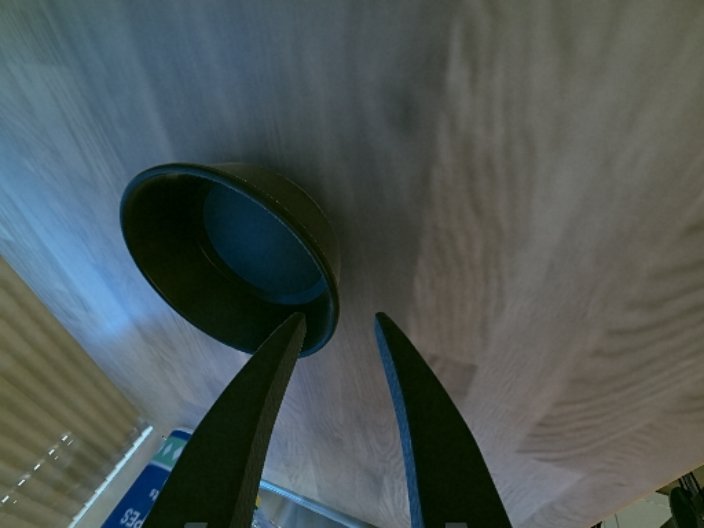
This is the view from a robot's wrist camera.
**Question:** Please compare pixel 142,264 and the black bowl located at 242,270 and say which is nearer to the camera.
**Answer:** pixel 142,264

**Question:** In terms of depth, which comes first from the camera: pixel 378,190 or pixel 524,65?
**Answer:** pixel 524,65

**Question:** Which is at a greater distance from the camera, pixel 611,113 or pixel 147,132?
**Answer:** pixel 147,132

**Question:** In this image, is pixel 25,74 over 0.3 m away from the camera?
**Answer:** no

**Question:** Estimate the distance from the camera to pixel 469,85.
**Answer:** approx. 0.119 m

**Question:** In three-dimensional space, how far apart are pixel 611,113 and the black bowl located at 242,270?
**Answer:** approx. 0.207 m

